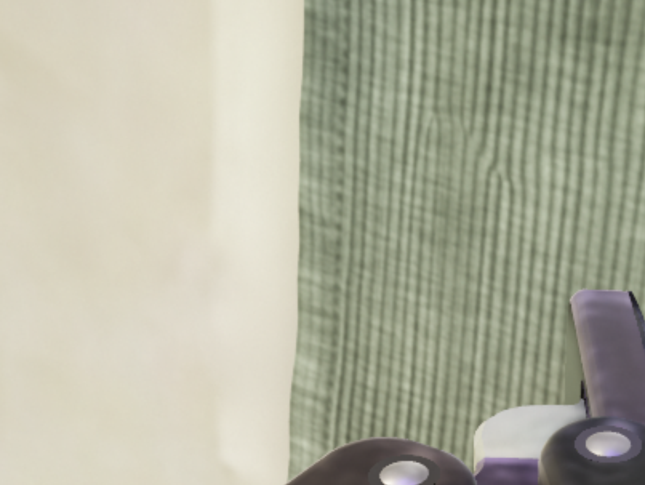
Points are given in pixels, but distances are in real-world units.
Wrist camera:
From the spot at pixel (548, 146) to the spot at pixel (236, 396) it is 11 cm.
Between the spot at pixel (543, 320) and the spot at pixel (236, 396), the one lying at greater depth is the spot at pixel (236, 396).
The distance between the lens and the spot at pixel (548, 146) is 26 cm.
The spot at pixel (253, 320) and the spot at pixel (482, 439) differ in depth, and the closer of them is the spot at pixel (482, 439).
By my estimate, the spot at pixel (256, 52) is 30 cm from the camera.
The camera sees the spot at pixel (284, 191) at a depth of 31 cm.
